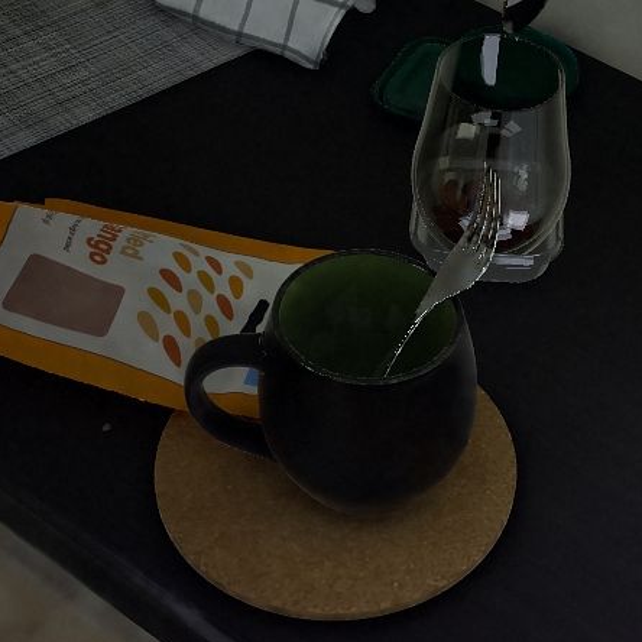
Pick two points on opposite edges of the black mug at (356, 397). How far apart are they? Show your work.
Physical size ≈ 11.7 cm
Edge pixels: (275, 295), (431, 490)
Size in the image = sqrt((431 - 275)^2 + (490 - 295)^2) = 250 px
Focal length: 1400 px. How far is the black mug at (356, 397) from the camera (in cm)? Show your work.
Depth = focal length * physical size / size in the image = 1400 * 11.7 / 250 = 65.5 cm
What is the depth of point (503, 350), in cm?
79.0
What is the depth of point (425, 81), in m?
0.937
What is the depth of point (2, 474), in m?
0.703
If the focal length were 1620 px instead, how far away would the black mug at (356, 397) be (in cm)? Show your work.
Depth = focal length * physical size / size in the image = 1620 * 11.7 / 250 = 75.8 cm
